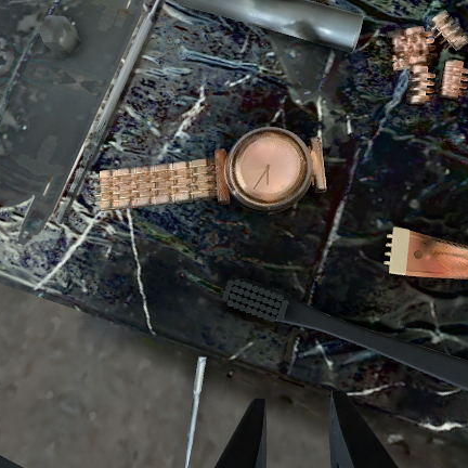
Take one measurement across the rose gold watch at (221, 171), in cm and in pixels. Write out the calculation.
Real span ~ 11.1 cm
Edges: (99, 171), (325, 171)
Span in the image = 325 - 99 = 226 px
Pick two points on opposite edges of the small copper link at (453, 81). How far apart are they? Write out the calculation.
Real span ~ 2.0 cm
Edges: (451, 100), (457, 60)
Span in the image = sqrt((457 - 451)**2 + (100 - 60)**2) = 40 px
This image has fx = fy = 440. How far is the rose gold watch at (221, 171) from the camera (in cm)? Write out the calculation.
Depth = focal length * real span / span in the image = 440 * 11.1 / 226 = 21.6 cm
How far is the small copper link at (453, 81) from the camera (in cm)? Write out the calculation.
Depth = focal length * real span / span in the image = 440 * 2.0 / 40 = 22.0 cm
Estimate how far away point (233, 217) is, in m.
0.214
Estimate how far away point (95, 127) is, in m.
0.223
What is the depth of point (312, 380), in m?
0.198
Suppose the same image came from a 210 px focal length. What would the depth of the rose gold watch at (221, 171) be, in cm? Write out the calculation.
Depth = focal length * real span / span in the image = 210 * 11.1 / 226 = 10.3 cm
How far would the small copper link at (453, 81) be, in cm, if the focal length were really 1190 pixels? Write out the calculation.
Depth = focal length * real span / span in the image = 1190 * 2.0 / 40 = 59.5 cm
